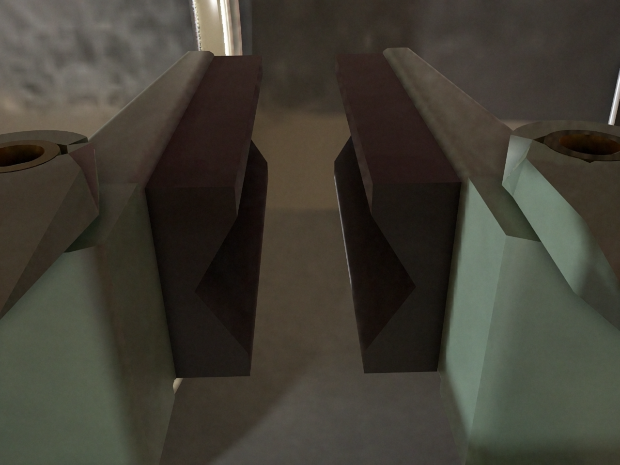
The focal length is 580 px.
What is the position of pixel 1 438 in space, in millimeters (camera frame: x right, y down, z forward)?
(-24, 16, 45)

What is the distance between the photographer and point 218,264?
0.202 feet

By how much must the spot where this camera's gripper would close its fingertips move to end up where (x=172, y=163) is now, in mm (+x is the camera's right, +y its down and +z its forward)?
(-11, 12, -42)

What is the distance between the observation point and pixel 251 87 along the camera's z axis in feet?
0.25

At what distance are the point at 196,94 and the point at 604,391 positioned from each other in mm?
55

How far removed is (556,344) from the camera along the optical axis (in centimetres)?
4.2

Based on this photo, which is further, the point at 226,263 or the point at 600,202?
the point at 226,263

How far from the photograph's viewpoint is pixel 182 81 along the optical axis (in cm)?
7.5

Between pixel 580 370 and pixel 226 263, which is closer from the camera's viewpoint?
pixel 580 370

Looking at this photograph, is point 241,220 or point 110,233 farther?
point 241,220

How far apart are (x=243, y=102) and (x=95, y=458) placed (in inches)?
1.64

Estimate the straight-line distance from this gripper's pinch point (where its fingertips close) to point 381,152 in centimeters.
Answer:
4.2

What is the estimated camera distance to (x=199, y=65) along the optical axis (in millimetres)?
83

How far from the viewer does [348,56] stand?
9.0 centimetres

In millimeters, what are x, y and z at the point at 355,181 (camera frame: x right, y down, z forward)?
(7, -7, 85)

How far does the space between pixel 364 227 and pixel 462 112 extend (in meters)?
0.02

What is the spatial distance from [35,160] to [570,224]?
34 millimetres

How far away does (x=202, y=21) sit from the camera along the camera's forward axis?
180 mm

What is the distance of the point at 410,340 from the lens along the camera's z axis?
5.7 centimetres

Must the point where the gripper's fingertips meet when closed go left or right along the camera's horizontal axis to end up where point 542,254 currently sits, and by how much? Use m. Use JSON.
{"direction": "right", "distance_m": 0.017}

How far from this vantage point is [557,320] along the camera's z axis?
0.04 m

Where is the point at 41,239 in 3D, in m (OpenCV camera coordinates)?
(-0.015, 0.000, 0.032)
